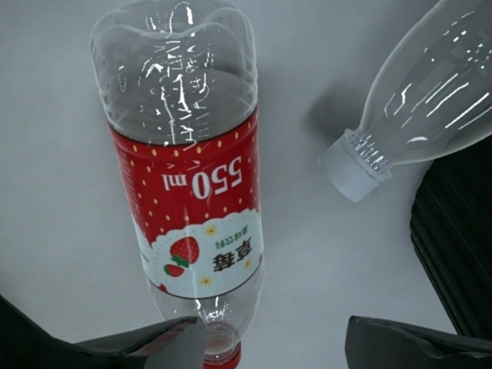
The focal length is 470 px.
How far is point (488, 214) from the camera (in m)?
0.235
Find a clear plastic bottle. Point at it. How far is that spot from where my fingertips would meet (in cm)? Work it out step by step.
Where the fingertips would meet: pixel (275, 303), depth ≈ 11.3 cm
Clear plastic bottle: pixel (195, 206), depth ≈ 19.2 cm
Forward = object depth - fingertip depth = 19.2 - 11.3 = 7.9 cm
Right of the fingertips ≈ -2.7 cm
Down from the fingertips ≈ -1.6 cm
Straight-line distance = √(forward² + right² + down²) = √(7.9² + (-2.7)² + (-1.6)²) = 8.5 cm
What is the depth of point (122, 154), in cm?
19.0
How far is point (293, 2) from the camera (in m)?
0.215
